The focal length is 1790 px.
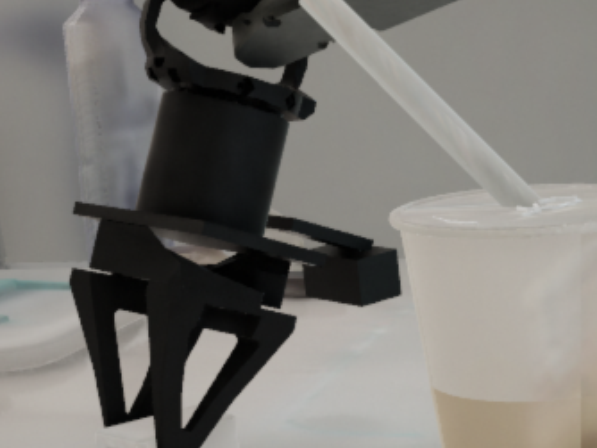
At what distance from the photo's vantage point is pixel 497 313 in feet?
1.867

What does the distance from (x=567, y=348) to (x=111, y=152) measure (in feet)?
2.401

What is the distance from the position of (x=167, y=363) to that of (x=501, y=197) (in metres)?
0.195

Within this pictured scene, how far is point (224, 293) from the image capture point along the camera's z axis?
0.745m

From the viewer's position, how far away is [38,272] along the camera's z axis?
124.3 cm

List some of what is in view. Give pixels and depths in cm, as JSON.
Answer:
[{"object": "drinking straw", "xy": [401, 75], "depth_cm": 61.4}]

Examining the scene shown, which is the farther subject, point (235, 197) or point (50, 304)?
point (50, 304)

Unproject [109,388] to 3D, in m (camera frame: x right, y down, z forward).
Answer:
(-0.082, 0.072, 0.782)

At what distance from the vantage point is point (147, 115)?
49.91 inches

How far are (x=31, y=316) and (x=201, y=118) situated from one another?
0.365 metres

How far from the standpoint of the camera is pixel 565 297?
0.565 meters

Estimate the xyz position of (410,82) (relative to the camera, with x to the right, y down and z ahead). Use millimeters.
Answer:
(38, -49, 614)

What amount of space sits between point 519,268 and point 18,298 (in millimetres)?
637

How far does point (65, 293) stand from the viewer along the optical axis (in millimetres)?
1155

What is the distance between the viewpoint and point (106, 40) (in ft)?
4.100

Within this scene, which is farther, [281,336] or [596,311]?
[281,336]

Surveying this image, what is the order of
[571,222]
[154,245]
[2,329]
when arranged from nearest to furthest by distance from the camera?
1. [571,222]
2. [154,245]
3. [2,329]

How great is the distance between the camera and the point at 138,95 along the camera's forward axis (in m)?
1.262
